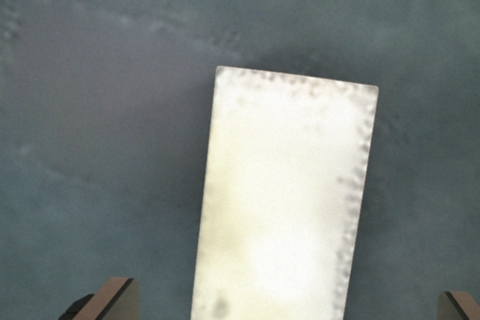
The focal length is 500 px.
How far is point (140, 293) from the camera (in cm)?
25.1
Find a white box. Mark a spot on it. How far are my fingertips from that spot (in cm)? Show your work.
Where the fingertips would meet: pixel (287, 306), depth ≈ 14.9 cm
White box: pixel (296, 155), depth ≈ 18.5 cm
Forward = object depth − fingertip depth = 18.5 − 14.9 = 3.6 cm
Right of the fingertips ≈ 0.4 cm
Down from the fingertips ≈ -4.5 cm
Total distance = √(forward² + right² + down²) = √(3.6² + 0.4² + (-4.5)²) = 5.8 cm
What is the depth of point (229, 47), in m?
0.230
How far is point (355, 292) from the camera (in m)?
0.248
